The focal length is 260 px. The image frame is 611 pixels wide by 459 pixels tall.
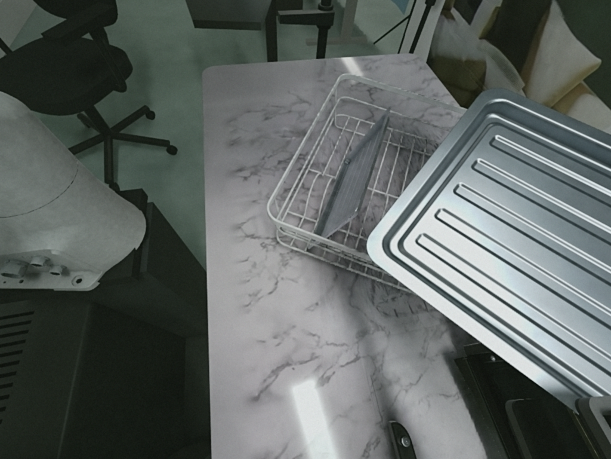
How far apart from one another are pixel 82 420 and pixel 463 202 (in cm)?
61.2

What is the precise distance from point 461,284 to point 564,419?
0.356 metres

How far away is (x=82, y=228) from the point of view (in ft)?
1.108

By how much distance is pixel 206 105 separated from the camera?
63.2 centimetres

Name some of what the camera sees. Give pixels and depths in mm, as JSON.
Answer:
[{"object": "white wire rack", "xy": [312, 235], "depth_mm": 351}]

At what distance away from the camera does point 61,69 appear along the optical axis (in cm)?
109.4

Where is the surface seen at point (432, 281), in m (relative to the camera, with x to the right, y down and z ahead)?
(0.081, 0.033, 0.166)

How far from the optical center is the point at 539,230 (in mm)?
162

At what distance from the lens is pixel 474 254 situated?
164 millimetres

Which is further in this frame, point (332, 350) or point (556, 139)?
point (332, 350)

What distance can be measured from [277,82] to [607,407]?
2.549ft

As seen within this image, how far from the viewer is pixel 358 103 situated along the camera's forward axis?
673 mm

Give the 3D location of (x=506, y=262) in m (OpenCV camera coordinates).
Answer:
(0.124, 0.020, 0.160)

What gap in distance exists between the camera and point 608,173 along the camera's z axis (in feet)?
0.540

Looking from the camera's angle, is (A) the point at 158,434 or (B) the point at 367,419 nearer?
(B) the point at 367,419

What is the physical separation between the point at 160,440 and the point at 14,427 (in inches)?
13.97

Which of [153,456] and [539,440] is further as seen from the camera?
[153,456]

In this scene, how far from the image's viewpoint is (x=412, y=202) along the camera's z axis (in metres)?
0.173
